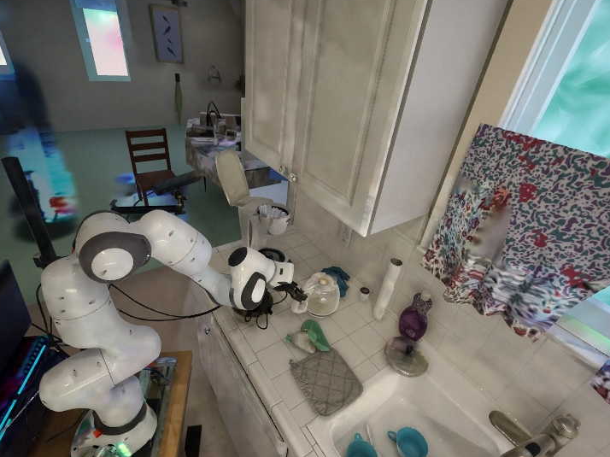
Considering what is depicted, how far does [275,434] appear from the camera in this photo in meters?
0.924

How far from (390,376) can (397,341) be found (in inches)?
5.22

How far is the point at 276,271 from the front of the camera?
3.192ft

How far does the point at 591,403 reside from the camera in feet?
2.615

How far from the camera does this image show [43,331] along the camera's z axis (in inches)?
79.54

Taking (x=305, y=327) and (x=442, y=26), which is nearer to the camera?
(x=442, y=26)

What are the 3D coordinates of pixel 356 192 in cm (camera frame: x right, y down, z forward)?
(14.3, -9.9, 85.0)

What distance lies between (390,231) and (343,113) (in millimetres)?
548

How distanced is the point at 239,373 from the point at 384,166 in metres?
0.871

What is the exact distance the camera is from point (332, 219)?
1.473 m

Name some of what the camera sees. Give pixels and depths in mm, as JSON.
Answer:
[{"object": "pan lid", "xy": [410, 358], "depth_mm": 1083}, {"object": "glass coffee carafe", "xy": [325, 294], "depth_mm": 1163}, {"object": "purple soap bottle", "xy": [418, 328], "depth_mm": 1127}]

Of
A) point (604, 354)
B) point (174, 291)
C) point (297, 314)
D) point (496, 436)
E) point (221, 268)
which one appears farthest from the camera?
point (174, 291)

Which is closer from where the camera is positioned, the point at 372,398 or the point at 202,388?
the point at 372,398

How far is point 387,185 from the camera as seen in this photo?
817mm

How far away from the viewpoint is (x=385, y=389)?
3.567 feet

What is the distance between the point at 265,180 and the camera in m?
2.949

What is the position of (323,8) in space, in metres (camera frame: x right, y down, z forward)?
(0.047, -0.568, 0.789)

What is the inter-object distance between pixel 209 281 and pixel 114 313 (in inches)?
10.28
